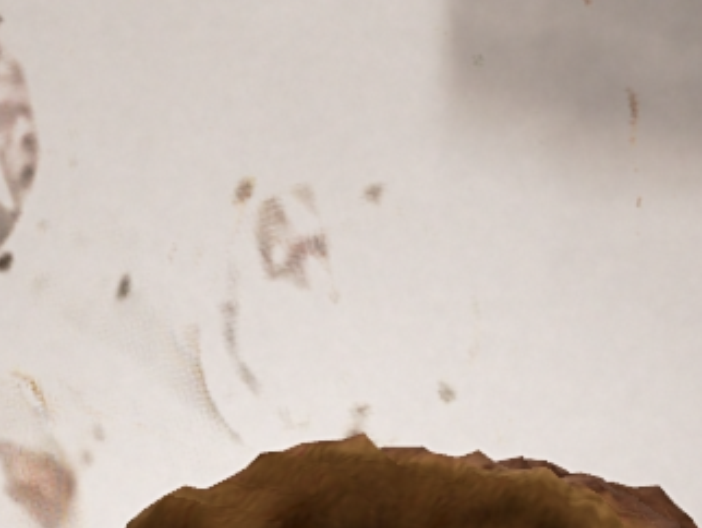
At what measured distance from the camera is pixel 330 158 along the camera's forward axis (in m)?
0.219

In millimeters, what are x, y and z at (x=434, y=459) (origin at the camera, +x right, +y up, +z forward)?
(7, -17, 105)

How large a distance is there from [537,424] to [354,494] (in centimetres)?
12.2

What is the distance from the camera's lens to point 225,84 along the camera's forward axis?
221mm

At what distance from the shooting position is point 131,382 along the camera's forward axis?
0.753 feet

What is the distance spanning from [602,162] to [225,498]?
126mm

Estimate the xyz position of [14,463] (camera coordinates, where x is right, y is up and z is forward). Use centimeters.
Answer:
(-6.4, -3.8, 23.5)

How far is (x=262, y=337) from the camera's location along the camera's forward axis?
8.83 inches

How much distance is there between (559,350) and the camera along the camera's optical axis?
8.47 inches

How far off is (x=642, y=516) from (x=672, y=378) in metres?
0.114

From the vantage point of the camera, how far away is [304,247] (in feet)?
0.726

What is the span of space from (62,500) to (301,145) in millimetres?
82

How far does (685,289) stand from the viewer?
0.690ft

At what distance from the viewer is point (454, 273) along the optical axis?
21.7 cm

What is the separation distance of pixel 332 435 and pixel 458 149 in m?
0.057

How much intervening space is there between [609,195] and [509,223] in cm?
1.8

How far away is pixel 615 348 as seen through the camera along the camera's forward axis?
213 millimetres

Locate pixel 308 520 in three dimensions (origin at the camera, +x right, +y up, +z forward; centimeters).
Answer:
(-0.3, -2.1, 9.8)
